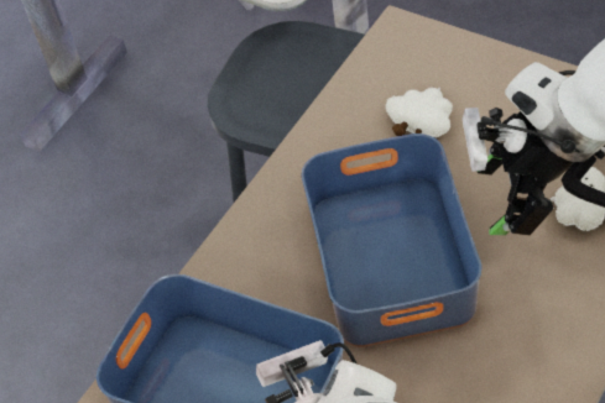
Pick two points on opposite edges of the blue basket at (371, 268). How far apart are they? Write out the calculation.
True span ≈ 21.5 cm
Edges: (320, 256), (466, 222)
Span in pixels = √((466 - 320)² + (256 - 222)²) = 150 px
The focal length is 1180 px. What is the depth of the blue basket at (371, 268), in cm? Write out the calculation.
Distance from the camera = focal length × true span / span in pixels = 1180 × 21.5 / 150 = 169.1 cm
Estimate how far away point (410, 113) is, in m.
1.749
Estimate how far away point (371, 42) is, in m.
1.889
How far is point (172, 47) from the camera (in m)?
3.200
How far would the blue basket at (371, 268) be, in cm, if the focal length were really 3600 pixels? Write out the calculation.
Distance from the camera = focal length × true span / span in pixels = 3600 × 21.5 / 150 = 516.0 cm
